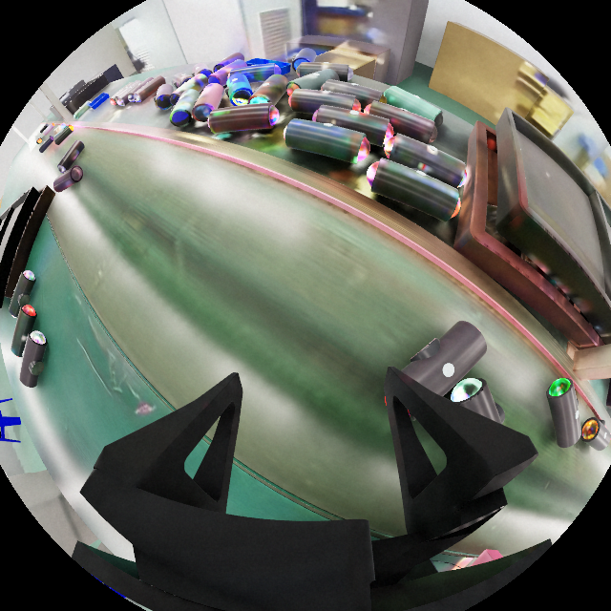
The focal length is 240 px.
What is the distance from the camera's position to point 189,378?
21.8 centimetres

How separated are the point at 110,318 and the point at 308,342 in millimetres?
262

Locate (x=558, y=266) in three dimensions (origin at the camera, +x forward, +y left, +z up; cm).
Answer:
(15.3, -28.1, 4.3)

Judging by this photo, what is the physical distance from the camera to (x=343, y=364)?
215 mm

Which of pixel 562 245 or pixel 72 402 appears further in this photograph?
pixel 72 402

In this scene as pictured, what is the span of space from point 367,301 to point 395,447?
0.156m

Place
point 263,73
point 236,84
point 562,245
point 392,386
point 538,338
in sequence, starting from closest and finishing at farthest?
1. point 392,386
2. point 562,245
3. point 538,338
4. point 236,84
5. point 263,73

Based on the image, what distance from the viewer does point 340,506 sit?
0.591 ft

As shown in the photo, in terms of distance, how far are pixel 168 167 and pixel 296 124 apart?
0.711ft

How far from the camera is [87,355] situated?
228mm

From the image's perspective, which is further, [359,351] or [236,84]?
[236,84]

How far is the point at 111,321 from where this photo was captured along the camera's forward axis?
0.780ft

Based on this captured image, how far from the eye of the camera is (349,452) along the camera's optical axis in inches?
7.68

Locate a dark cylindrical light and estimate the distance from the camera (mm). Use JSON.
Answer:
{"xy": [457, 354], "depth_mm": 169}

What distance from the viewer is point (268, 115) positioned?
0.260 m

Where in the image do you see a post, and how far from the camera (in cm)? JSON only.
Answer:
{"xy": [570, 347], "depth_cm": 19.0}

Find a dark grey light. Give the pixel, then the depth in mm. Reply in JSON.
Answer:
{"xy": [422, 197], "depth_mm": 215}

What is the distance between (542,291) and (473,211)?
12.7cm

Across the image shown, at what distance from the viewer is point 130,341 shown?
23.0 cm

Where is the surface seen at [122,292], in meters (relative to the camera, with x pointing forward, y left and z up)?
(0.246, 0.239, 0.017)
